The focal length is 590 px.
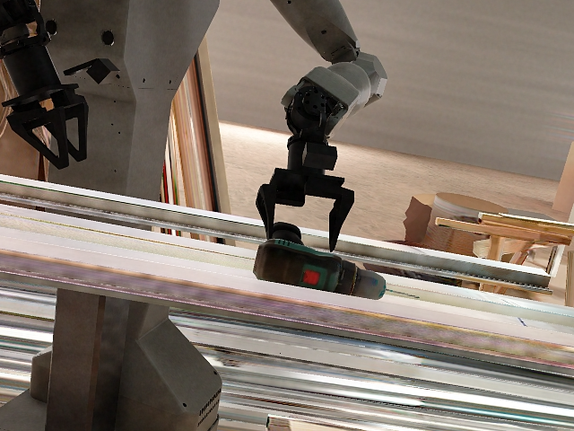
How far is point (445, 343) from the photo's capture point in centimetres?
71.4

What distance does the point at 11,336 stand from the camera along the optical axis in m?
1.964

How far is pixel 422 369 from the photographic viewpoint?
2100 mm

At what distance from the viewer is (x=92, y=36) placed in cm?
105.8

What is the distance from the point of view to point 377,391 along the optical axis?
6.607 ft

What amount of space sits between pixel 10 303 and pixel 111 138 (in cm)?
117.0

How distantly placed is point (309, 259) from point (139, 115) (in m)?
0.566

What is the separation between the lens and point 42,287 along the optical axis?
7.006 feet

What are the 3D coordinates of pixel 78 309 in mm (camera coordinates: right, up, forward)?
(-450, -202, 1275)

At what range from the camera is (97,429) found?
4.479 ft

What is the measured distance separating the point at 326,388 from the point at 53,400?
957 mm

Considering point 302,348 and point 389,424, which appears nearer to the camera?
point 389,424

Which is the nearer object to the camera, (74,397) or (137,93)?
(137,93)

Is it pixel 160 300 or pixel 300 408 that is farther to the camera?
pixel 300 408

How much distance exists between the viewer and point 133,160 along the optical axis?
1.171m

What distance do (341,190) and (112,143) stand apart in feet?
1.741

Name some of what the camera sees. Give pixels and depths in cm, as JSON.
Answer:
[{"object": "long straight profile", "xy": [242, 228], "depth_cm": 105.1}, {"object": "shiny metal profile", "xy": [360, 390], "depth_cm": 201.1}, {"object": "long thin profile", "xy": [335, 400], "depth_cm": 198.1}]

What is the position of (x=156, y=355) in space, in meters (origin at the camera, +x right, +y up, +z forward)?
(-0.331, -0.354, 1.498)
